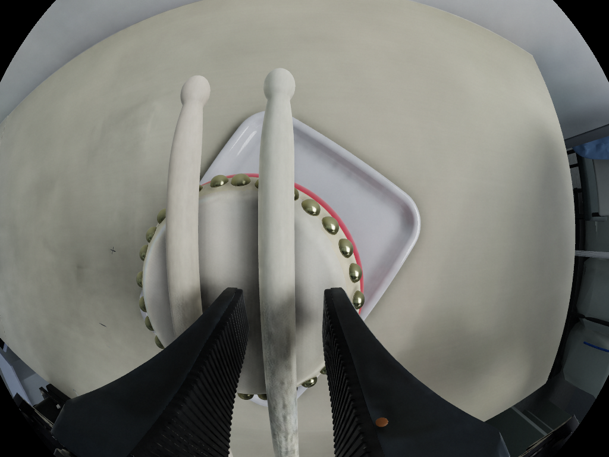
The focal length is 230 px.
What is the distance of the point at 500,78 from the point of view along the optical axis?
214 mm

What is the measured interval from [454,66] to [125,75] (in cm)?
45.6

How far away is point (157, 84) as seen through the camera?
210 mm

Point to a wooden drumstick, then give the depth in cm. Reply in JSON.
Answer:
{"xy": [181, 152], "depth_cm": 8.3}

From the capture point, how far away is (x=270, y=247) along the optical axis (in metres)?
0.084

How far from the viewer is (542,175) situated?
21.3 cm

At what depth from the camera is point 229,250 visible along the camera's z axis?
0.320 ft

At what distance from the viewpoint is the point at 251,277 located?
0.320 ft

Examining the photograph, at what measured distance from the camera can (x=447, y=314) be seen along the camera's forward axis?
21.0 cm

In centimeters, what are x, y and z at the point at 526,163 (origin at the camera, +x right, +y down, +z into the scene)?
(31.2, -9.1, 21.2)

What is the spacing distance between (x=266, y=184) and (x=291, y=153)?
0.051ft

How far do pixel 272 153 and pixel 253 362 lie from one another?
9.4 centimetres

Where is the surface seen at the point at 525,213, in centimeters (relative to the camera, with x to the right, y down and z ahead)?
(29.6, -2.0, 21.2)

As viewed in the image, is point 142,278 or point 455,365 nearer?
point 142,278

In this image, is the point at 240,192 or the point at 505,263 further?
the point at 505,263

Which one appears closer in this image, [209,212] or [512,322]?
[209,212]

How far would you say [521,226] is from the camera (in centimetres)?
21.1

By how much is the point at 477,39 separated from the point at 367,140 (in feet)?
1.040
